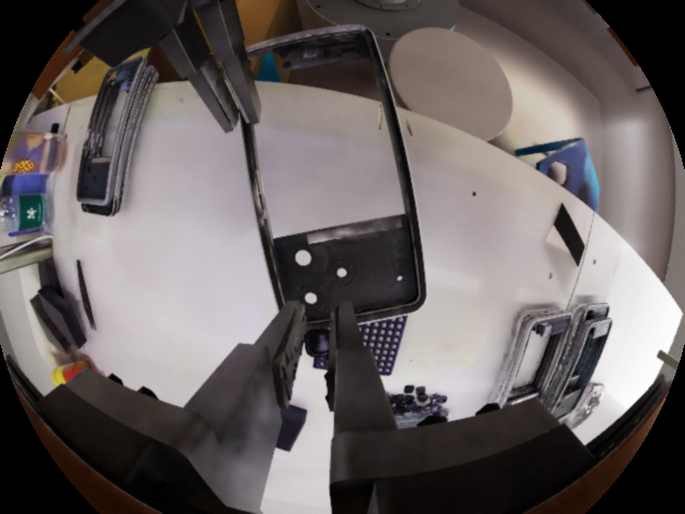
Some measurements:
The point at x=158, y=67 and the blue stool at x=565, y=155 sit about 39.5 in from each other.
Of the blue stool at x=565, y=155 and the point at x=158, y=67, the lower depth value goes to the point at x=158, y=67.
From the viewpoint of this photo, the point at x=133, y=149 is 6.9 in away.
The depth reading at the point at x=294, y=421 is 8.6 in.
